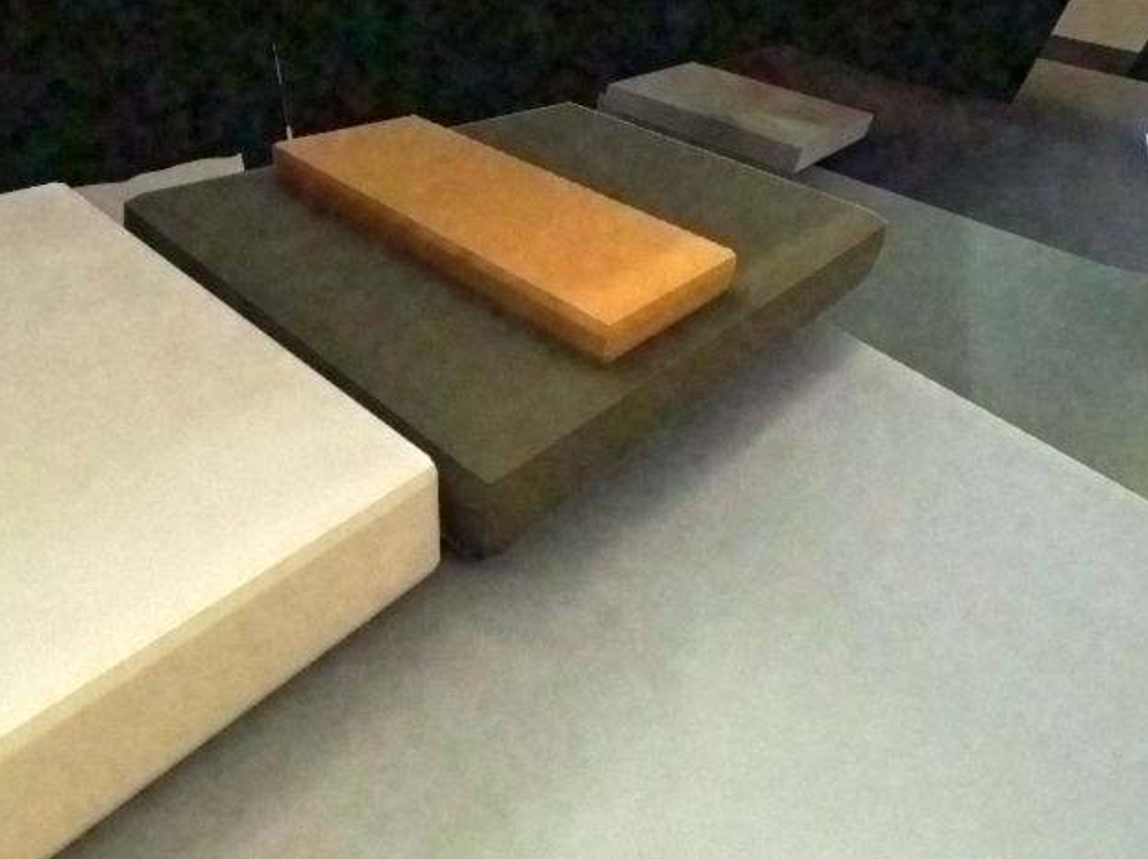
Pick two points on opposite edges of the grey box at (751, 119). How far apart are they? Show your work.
True span: about 12.1 cm
Opposite edges: (619, 81), (844, 147)
Span in pixels = sqrt((844 - 619)^2 + (147 - 81)^2) = 234 px
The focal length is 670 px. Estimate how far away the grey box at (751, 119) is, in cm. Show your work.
Distance = focal length * true span / span in pixels = 670 * 12.1 / 234 = 34.6 cm
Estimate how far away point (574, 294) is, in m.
0.139
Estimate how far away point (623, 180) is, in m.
0.224
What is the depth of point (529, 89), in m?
0.714
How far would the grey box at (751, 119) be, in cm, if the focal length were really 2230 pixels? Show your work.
Distance = focal length * true span / span in pixels = 2230 * 12.1 / 234 = 115.3 cm
